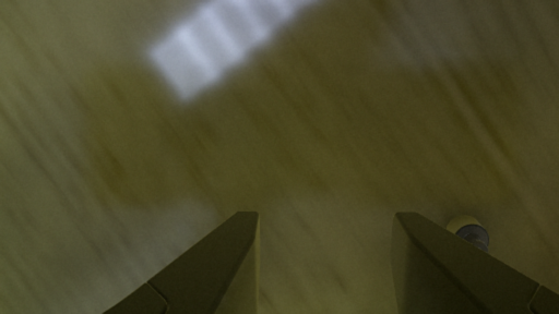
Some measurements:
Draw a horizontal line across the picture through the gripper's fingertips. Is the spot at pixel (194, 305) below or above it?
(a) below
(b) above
a
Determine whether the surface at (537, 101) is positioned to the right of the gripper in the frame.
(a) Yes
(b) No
a
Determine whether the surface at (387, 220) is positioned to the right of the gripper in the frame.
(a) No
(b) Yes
b
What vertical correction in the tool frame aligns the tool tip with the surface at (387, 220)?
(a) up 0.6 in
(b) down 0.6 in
b
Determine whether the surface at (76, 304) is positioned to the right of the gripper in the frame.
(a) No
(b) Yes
a
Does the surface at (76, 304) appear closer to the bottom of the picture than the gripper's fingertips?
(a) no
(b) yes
b
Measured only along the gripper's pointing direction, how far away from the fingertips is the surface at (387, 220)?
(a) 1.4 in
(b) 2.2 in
a
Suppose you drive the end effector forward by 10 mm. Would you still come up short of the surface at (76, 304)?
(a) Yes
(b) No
a
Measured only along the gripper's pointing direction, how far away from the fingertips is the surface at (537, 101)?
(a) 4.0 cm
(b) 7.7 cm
a
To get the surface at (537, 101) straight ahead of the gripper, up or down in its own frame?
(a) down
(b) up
b
